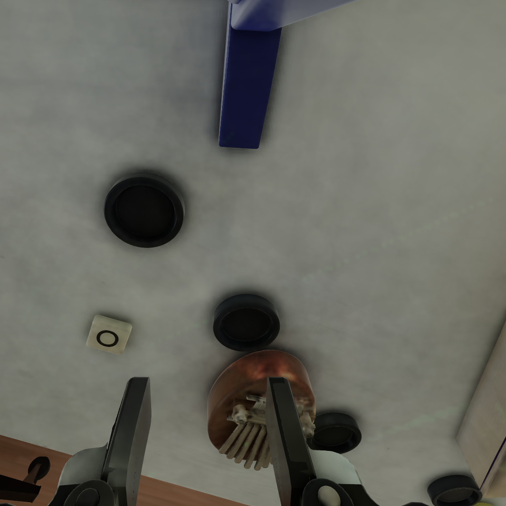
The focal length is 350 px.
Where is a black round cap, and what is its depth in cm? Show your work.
Location: (247, 311)
Edges: (212, 322), (279, 322)
Apparent span = 279 - 212 = 67 px
Real span ≈ 3.1 cm
Distance from the camera = focal length × real span / apparent span = 350 × 3.1 / 67 = 16.2 cm
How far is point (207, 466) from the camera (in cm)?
22.9
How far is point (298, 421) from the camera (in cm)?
10.7
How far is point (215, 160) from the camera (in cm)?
13.3
